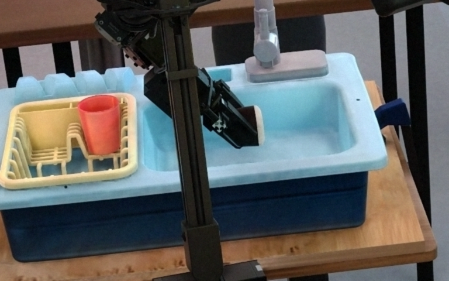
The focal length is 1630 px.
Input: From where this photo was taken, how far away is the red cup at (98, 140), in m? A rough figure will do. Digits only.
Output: 1.7
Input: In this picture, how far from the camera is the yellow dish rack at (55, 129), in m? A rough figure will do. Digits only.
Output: 1.7
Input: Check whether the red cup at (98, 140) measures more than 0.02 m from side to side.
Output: yes
